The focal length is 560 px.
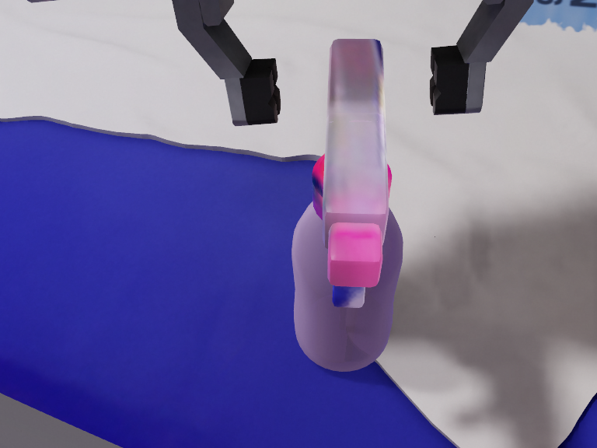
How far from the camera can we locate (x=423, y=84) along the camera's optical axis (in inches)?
17.28

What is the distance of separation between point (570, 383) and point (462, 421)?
61mm

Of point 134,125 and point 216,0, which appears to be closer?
point 216,0

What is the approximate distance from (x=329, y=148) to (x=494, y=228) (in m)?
0.217

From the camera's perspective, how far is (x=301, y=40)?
19.10 inches

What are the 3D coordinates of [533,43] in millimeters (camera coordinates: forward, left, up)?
(448, -187, 143)

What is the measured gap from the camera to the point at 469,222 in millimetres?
357

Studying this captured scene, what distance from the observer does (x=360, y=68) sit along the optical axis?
19.2cm

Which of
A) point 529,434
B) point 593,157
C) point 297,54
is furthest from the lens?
point 297,54

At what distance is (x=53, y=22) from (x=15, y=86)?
0.090 metres

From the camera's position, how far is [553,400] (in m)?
0.292

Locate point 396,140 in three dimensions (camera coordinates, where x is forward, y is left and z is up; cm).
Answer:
(40.4, -7.0, 6.0)

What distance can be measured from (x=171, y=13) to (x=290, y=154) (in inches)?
8.82

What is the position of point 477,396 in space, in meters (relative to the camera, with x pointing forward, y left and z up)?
(0.297, -0.094, -0.091)

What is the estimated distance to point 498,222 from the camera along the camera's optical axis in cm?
35.7

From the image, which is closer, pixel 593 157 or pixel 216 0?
pixel 216 0

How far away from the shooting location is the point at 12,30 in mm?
544

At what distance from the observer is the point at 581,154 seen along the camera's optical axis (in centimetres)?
38.3

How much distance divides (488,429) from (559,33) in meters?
0.327

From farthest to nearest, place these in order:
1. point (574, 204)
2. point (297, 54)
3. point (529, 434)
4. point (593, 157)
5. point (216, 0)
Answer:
point (297, 54), point (593, 157), point (574, 204), point (529, 434), point (216, 0)

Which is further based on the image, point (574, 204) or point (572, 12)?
point (572, 12)

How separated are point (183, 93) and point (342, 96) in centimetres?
30.8

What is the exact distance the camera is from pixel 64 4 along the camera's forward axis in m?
0.562
